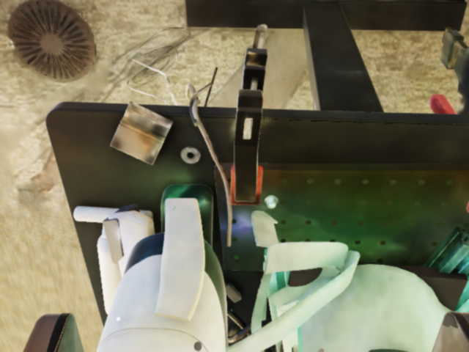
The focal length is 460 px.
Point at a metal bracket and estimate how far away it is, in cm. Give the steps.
Pixel: (140, 129)
Edge pixels: (130, 155), (151, 111)
Span in pixels = sqrt((151 - 130)**2 + (155 - 111)**2) = 49 px
True span ~ 4.5 cm
Depth = focal length * true span / span in pixels = 460 * 4.5 / 49 = 42.2 cm
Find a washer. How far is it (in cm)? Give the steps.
Pixel: (190, 149)
Edge pixels: (181, 154), (200, 154)
Span in pixels = 200 - 181 = 19 px
True span ~ 1.8 cm
Depth = focal length * true span / span in pixels = 460 * 1.8 / 19 = 43.6 cm
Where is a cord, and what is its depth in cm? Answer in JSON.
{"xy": [229, 243], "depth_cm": 47.7}
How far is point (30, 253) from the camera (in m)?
1.606
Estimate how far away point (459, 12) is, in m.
0.983
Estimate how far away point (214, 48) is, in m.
1.134
